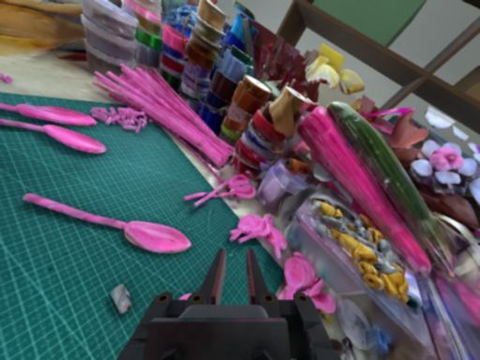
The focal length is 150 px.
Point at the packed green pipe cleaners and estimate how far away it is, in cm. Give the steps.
Location: (357, 135)
Edge pixels: (387, 193), (409, 177)
Apparent size = √((409 − 387)² + (193 − 177)²) = 27 px
Physical size ≈ 4.6 cm
Depth = focal length × physical size ÷ apparent size = 150 × 4.6 ÷ 27 = 25.6 cm
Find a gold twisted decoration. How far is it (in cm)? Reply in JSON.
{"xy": [350, 247], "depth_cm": 21.9}
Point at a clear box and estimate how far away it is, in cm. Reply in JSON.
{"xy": [310, 245], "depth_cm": 26.4}
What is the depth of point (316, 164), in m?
0.304
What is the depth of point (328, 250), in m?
0.203
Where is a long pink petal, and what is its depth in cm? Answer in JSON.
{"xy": [155, 242], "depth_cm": 17.7}
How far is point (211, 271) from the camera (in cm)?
12.4
